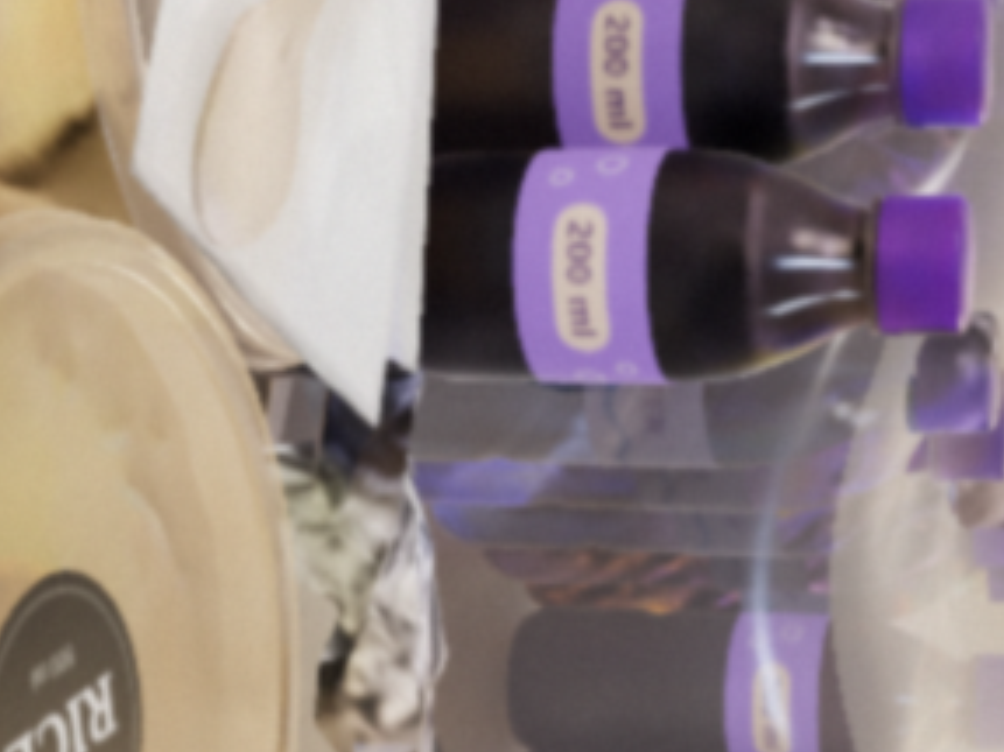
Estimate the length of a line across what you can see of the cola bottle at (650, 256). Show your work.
Real size ≈ 4.9 cm
Edges: (650, 147), (650, 384)
Size in pixels = 384 − 147 = 237 px
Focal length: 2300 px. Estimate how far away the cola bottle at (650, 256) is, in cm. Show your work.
Distance = focal length × real size / size in pixels = 2300 × 4.9 / 237 = 47.6 cm
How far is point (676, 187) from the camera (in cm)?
46.8
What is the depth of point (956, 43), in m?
0.481
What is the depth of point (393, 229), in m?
0.440
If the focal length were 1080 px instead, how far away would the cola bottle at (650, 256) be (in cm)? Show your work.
Distance = focal length × real size / size in pixels = 1080 × 4.9 / 237 = 22.3 cm
